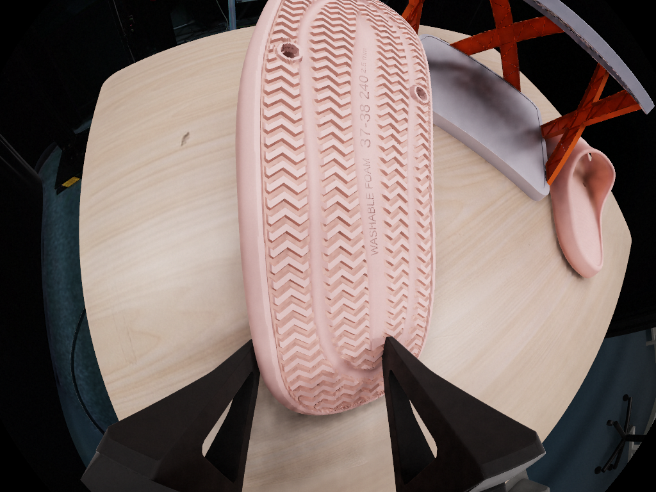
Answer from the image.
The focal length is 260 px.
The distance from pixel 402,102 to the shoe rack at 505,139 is 20.3cm.
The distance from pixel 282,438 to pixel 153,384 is 8.4cm.
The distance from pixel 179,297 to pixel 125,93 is 26.2cm.
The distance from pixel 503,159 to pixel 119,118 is 39.3cm.
